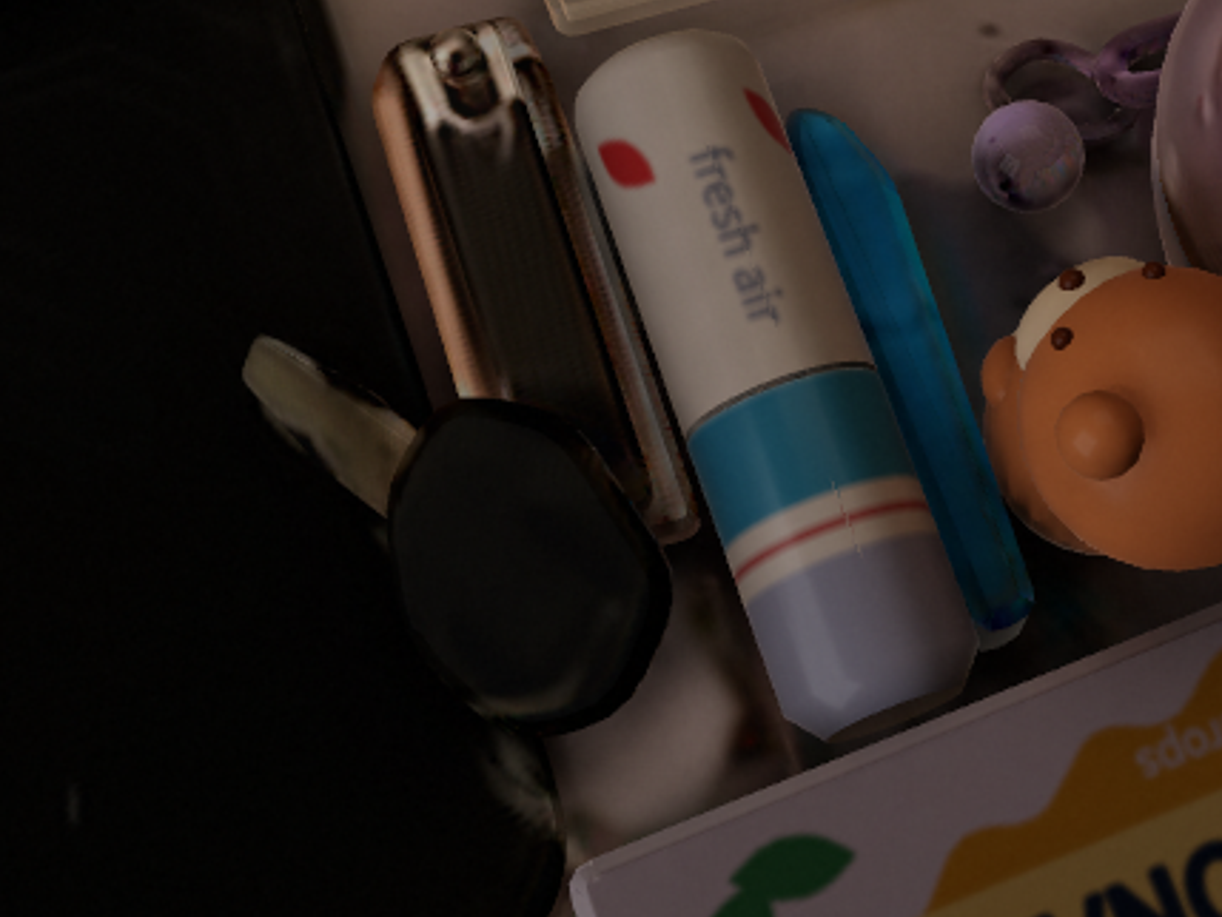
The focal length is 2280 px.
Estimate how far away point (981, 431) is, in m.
0.205
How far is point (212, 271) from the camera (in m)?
0.206
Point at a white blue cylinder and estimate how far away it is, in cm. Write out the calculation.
Location: (656, 160)
Edges: (642, 40), (898, 723)
Apparent size = sqrt((898 - 642)^2 + (723 - 40)^2) = 729 px
Actual size ≈ 6.2 cm
Depth = focal length * actual size / apparent size = 2280 * 6.2 / 729 = 19.4 cm
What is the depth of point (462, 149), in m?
0.203
